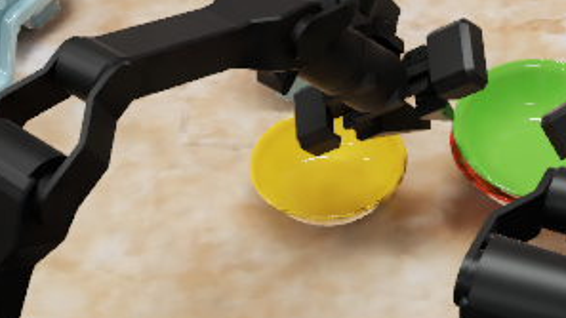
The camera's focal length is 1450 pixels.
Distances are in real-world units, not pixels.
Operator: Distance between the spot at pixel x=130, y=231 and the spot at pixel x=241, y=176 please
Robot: 0.4 feet.
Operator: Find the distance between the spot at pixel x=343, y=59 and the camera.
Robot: 3.8 feet.
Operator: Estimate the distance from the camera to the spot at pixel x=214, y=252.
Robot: 4.4 feet.
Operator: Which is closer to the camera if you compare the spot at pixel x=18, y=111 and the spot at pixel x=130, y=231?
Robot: The spot at pixel x=18, y=111.
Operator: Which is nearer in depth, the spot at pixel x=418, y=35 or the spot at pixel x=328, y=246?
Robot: The spot at pixel x=328, y=246.
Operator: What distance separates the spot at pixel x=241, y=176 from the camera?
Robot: 4.6 feet.
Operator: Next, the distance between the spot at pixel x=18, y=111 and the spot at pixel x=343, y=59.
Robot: 0.9 feet.
